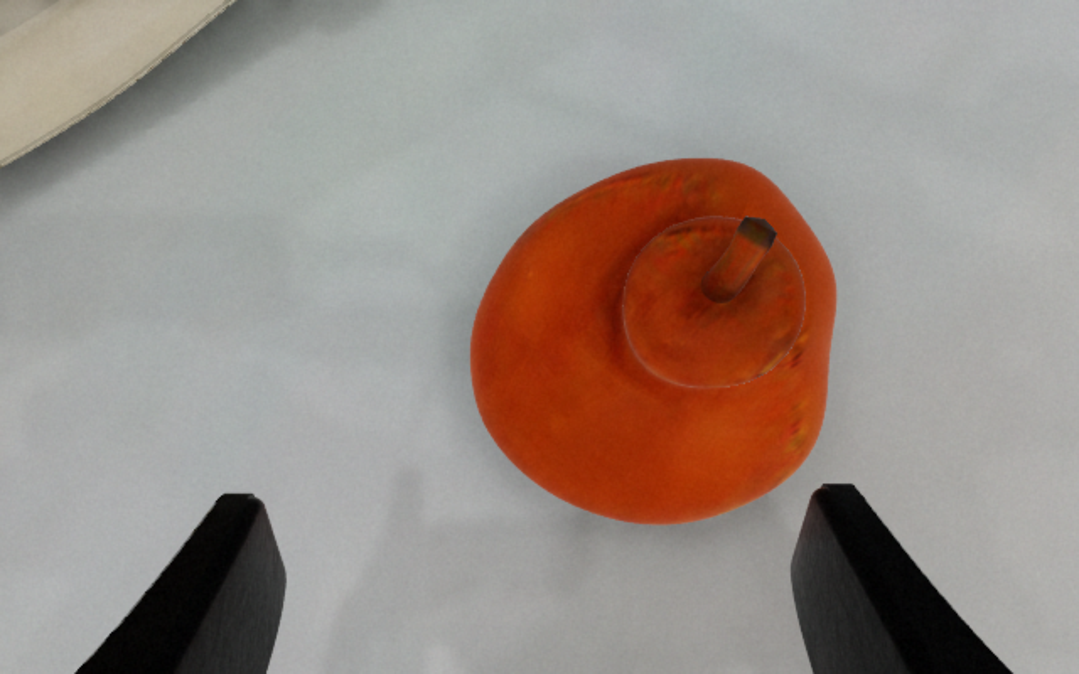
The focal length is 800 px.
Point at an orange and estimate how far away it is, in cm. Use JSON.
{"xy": [648, 391], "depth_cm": 16.3}
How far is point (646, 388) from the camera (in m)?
0.162
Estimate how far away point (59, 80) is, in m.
0.215
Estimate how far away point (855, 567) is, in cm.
10.3
